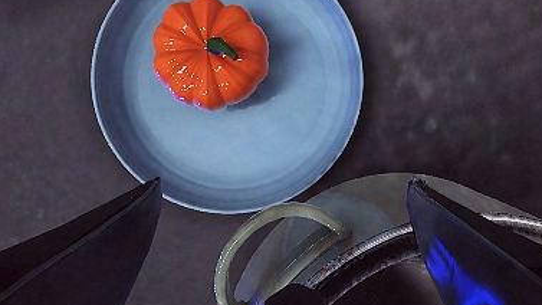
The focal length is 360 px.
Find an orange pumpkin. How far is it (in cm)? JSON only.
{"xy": [189, 62], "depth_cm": 23.1}
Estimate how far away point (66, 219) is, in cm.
27.8
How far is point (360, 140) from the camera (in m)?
0.299
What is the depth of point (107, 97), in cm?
26.6
